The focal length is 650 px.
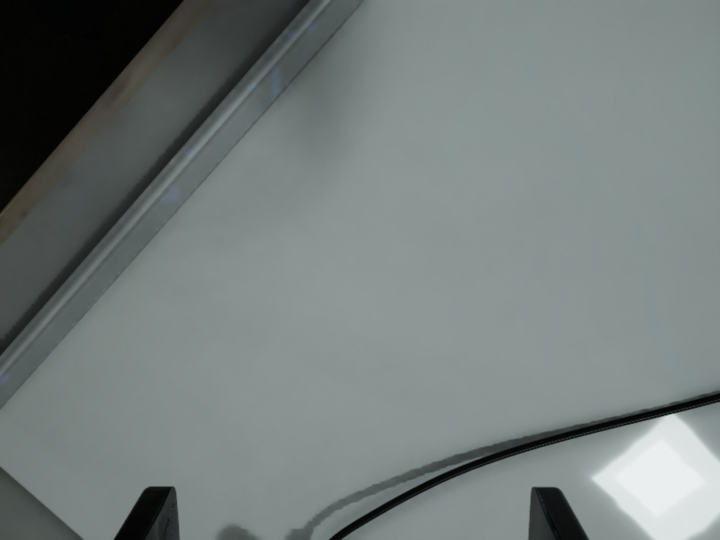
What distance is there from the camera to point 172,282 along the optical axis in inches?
12.64

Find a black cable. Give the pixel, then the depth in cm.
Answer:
[642,417], 31.0 cm

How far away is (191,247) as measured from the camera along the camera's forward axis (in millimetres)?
317

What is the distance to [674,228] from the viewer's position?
295 millimetres

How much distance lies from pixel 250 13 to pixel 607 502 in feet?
0.954

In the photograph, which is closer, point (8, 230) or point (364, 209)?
point (364, 209)

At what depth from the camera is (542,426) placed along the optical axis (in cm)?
31.8

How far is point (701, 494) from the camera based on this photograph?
0.317 m

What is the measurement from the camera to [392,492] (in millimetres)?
332

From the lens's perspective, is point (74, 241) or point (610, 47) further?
point (74, 241)

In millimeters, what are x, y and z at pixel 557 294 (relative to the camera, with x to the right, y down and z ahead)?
(92, 12, 306)

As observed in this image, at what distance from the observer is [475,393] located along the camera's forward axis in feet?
1.044

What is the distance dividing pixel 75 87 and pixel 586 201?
3.334ft

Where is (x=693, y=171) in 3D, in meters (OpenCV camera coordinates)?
(0.147, -0.044, 0.290)

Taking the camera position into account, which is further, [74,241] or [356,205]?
[74,241]

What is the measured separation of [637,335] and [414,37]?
0.171 meters

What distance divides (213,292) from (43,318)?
0.291ft

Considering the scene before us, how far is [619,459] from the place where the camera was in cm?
31.8
